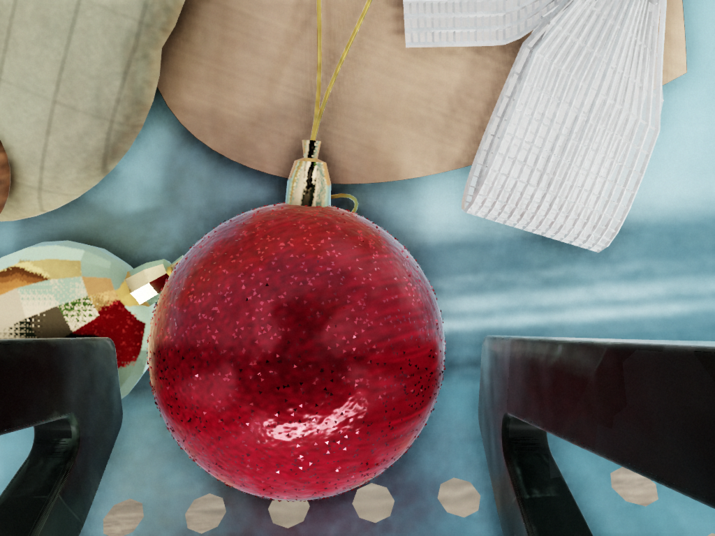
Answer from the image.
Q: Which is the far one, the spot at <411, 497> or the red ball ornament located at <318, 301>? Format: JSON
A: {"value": "spot at <411, 497>"}
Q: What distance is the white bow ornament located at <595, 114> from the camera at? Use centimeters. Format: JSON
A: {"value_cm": 7.9}
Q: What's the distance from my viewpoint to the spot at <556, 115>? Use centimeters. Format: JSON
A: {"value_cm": 8.0}
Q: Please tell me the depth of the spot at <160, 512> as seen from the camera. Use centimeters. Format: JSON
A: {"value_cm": 9.8}
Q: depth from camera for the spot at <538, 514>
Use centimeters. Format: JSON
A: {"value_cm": 7.0}
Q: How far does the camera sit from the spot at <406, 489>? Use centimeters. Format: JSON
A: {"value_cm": 9.7}
